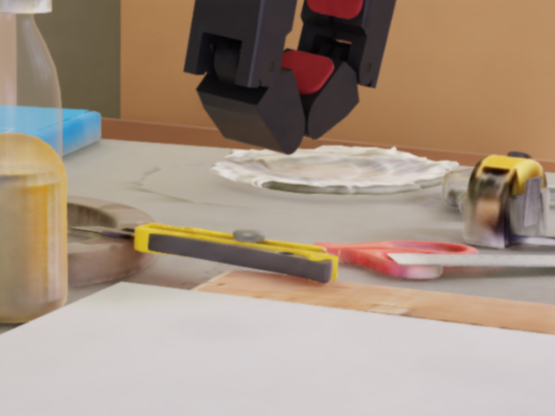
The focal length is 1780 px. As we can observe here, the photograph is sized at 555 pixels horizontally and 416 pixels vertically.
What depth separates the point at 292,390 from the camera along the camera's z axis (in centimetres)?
78.9

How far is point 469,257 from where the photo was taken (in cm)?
112.1

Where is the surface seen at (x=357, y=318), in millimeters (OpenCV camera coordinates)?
(41, 57, 917)

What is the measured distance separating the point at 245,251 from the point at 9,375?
0.260 m

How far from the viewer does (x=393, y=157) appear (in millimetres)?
1480

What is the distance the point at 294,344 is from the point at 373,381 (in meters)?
0.070

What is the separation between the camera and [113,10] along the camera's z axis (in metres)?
2.707

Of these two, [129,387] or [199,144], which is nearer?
[129,387]

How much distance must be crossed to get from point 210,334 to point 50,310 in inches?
5.44

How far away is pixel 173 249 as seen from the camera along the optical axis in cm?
107.0

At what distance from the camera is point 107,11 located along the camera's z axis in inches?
106.79

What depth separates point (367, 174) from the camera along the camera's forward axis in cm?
143.0

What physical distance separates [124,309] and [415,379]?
18.3cm

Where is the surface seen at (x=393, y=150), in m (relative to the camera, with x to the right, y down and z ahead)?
(0.098, -0.049, 1.511)

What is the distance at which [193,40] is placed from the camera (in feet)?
2.970

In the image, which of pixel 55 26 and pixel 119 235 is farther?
pixel 55 26

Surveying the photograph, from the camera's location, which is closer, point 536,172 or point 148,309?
point 148,309
